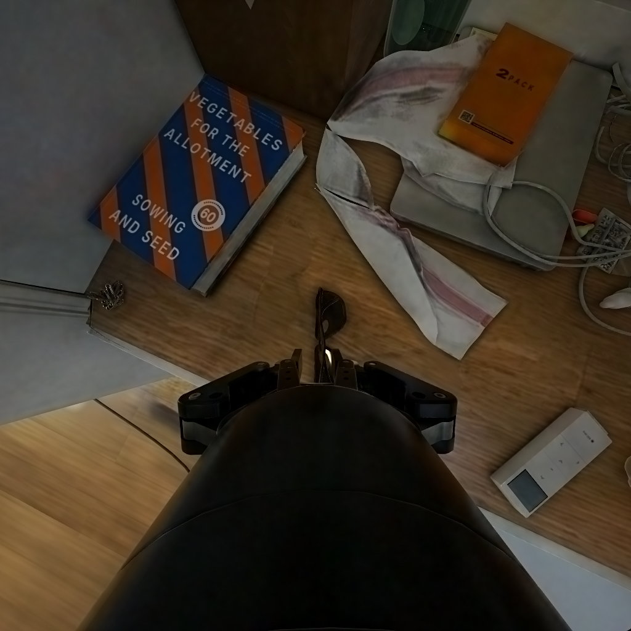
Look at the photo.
(1) Camera-to-spot at x=251, y=262 range? [centimeters] Format: JSON
Solution: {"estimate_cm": 25.0}
(2) Depth estimate for the crumpled white sheet near x=440, y=303, please. [centimeters] Format: JSON
Solution: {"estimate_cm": 22.5}
(3) Give an estimate of the distance between the tangled white cables near x=493, y=223 and the paper clips near x=112, y=297. [centimeters] Format: JSON
Solution: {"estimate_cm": 48.5}
(4) Roughly how far is the white remote control near x=578, y=433 from the orange box near x=518, y=101 in the actual scene? [centimeters] Format: JSON
Solution: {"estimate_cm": 39.8}
(5) the depth at the paper clips near x=112, y=297? [centimeters] Format: JSON
Solution: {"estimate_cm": 24.2}
(6) Estimate depth: the tangled white cables near x=493, y=223. [centimeters] Format: JSON
Solution: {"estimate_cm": 22.5}
